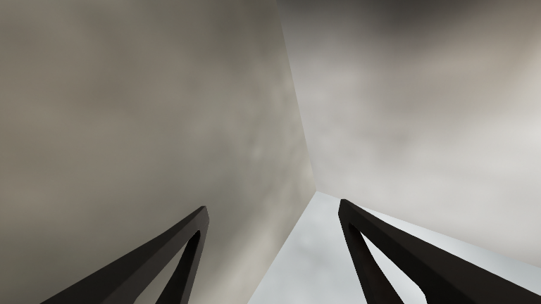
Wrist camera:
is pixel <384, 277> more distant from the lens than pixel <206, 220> no
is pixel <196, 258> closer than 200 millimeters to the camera yes
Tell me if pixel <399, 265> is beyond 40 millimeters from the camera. yes
